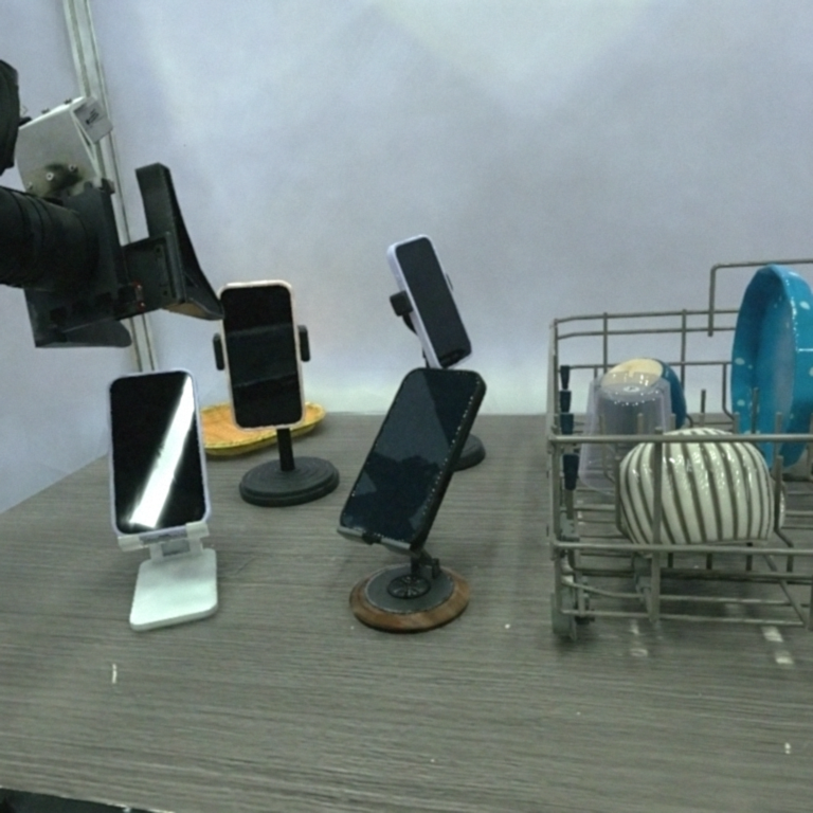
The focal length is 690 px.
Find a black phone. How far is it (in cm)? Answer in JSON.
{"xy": [407, 503], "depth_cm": 50.5}
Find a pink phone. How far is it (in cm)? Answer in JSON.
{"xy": [274, 349], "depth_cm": 69.9}
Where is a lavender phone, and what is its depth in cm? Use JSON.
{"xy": [155, 415], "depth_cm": 59.6}
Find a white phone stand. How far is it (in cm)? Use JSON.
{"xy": [170, 576], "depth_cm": 59.6}
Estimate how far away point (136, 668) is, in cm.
49.1
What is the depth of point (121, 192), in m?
1.07
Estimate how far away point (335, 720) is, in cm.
42.6
